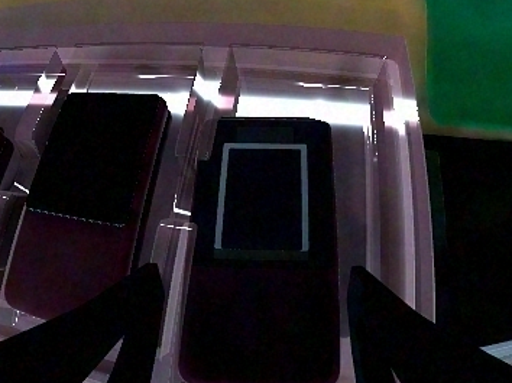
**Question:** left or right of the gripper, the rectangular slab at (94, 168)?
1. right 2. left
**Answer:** 2

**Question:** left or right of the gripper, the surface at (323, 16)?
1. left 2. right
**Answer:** 2

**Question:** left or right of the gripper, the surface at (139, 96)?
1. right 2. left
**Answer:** 2

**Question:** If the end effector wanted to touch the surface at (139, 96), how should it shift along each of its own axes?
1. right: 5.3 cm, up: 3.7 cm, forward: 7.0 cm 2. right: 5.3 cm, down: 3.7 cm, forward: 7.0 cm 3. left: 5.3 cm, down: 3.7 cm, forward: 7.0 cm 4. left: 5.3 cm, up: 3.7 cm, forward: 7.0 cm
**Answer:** 4

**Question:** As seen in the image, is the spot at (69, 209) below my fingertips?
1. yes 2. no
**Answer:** 2

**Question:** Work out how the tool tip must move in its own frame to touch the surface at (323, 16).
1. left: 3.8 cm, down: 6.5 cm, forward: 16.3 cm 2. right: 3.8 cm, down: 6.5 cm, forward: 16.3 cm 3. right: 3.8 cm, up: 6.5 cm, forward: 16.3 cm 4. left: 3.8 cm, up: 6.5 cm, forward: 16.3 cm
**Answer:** 3

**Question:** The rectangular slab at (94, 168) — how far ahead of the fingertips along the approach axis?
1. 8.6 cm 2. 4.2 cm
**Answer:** 2

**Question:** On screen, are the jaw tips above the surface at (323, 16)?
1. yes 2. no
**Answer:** 2

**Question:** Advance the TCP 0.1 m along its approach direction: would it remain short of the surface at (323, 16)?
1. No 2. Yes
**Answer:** 2

